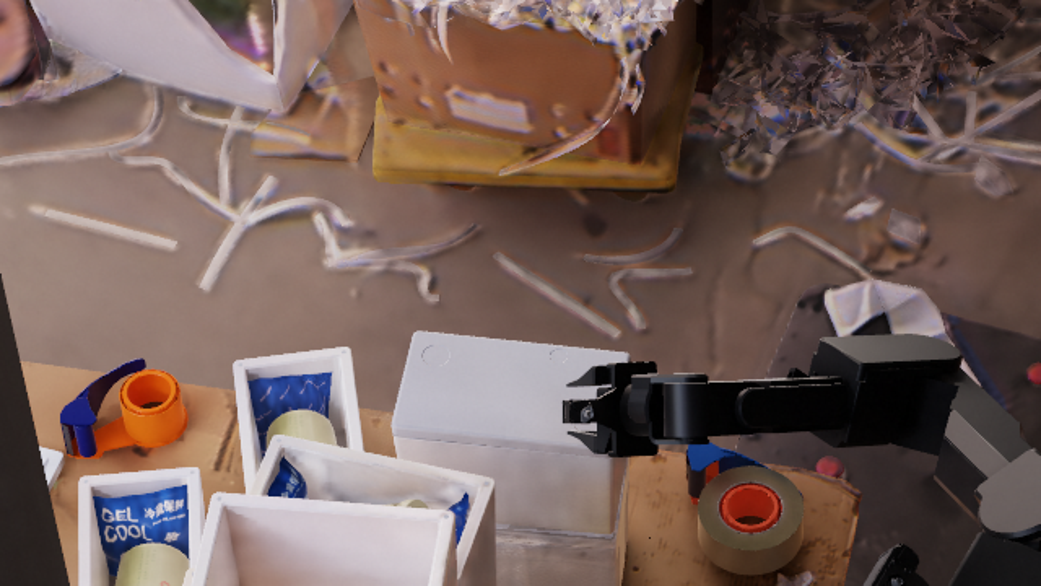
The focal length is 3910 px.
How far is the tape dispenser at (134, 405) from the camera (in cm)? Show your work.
Actual size ≈ 15.3 cm
Edges: (60, 420), (180, 396)
Apparent size = √((180 - 60)² + (420 - 396)²) = 122 px
Depth = focal length · actual size / apparent size = 3910 · 15.3 / 122 = 490.4 cm
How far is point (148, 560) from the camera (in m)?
4.645
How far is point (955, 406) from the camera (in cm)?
421.8
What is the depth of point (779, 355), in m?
5.648
